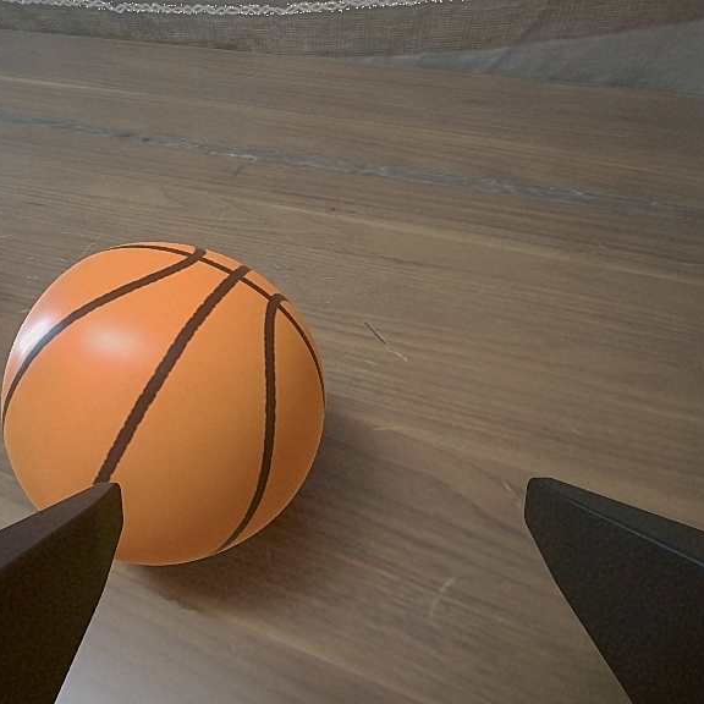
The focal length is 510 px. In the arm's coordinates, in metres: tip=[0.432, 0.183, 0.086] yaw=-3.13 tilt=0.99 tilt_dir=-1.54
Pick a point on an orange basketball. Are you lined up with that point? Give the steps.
Orange basketball: at (221, 457)
Going straight down, the gripper lands at: (317, 642)
Gap right in the picture ≈ -0.028 m
Gap up in the picture ≈ 0.027 m
Picture right, in the arm's axes = (cos(yaw), sin(yaw)) = (cos(-3.13), sin(-3.13)) = (-1.000, -0.012)
Picture up, in the arm's axes = (-sin(yaw), cos(yaw)) = (0.012, -1.000)
Move = gap right · picture right + gap up · picture up = -0.028 · (-1.000, -0.012) + 0.027 · (0.012, -1.000) = (0.028, -0.027) m
New position = tip + move = (0.432, 0.183) + (0.028, -0.027) = (0.460, 0.156) m
Distance to move = √(0.028² + (-0.027)²) = 0.039 m
Lined up (within 0.02 m)? 0.039 ≥ 0.02, so no
